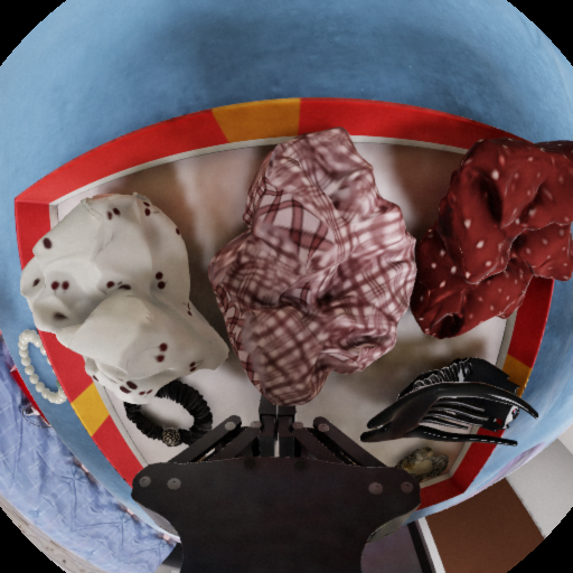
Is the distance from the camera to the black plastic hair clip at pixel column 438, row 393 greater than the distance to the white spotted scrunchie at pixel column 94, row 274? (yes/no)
yes
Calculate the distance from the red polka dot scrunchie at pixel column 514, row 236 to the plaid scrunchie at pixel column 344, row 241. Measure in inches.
approx. 2.3 inches
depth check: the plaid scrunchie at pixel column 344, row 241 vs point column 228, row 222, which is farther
point column 228, row 222
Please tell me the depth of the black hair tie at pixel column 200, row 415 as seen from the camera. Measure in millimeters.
approx. 118 millimeters
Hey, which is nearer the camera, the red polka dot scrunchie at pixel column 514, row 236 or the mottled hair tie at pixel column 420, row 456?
the red polka dot scrunchie
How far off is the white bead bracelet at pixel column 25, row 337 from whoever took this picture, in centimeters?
approx. 11.3 centimeters
